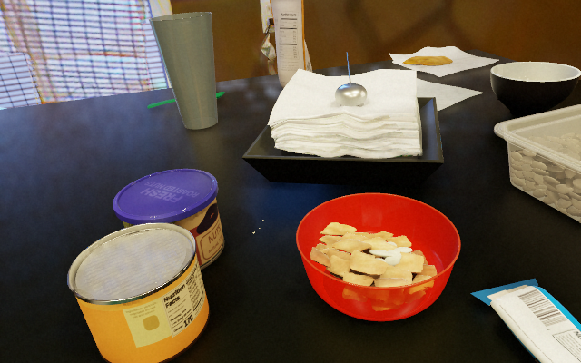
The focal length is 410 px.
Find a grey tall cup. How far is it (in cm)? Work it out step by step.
Position in the image: (197, 69)
Opposite edges: (179, 13), (189, 128)
Size in the image = sqrt((189 - 179)**2 + (128 - 13)**2) = 115 px
Physical size ~ 18.7 cm
Distance from the camera = focal length * physical size / size in the image = 410 * 18.7 / 115 = 66.7 cm
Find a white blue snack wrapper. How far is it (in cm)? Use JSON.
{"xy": [556, 342], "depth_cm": 24.8}
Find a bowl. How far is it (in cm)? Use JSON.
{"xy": [529, 81], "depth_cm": 55.5}
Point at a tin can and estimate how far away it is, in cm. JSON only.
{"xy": [165, 306], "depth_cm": 26.0}
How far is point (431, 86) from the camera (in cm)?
77.7
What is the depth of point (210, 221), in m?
0.355
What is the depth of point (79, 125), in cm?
75.5
